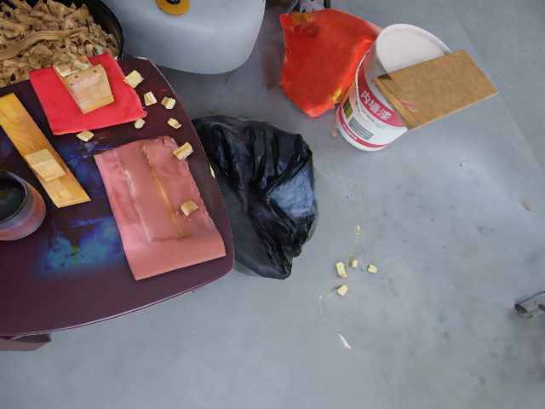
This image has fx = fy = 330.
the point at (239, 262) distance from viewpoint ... 34.8 in.
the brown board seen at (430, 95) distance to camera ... 38.7 in.
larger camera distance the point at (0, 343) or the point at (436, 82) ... The point at (436, 82).
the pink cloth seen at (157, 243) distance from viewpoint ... 22.2 in.
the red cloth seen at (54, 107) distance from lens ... 23.5 in.
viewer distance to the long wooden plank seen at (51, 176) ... 21.2 in.
